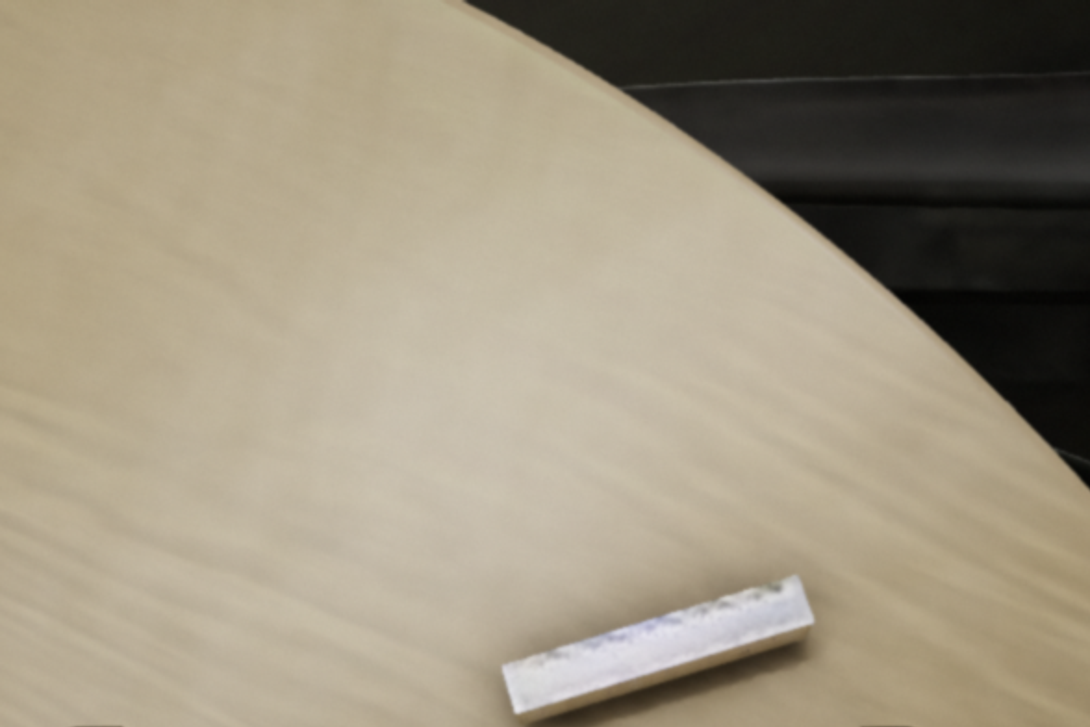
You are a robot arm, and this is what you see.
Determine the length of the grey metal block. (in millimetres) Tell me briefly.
Estimated 58 mm.

